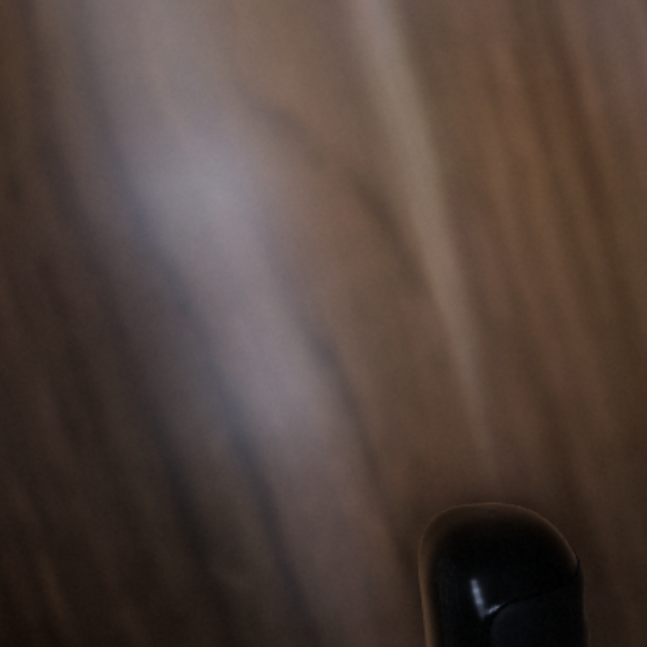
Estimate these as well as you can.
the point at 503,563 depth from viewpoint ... 9.3 cm.
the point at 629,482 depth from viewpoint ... 11.4 cm.
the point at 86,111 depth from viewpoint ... 11.5 cm.
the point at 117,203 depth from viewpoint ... 11.5 cm.
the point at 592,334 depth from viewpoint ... 11.4 cm.
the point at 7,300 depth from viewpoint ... 11.6 cm.
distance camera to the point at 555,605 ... 9.2 cm.
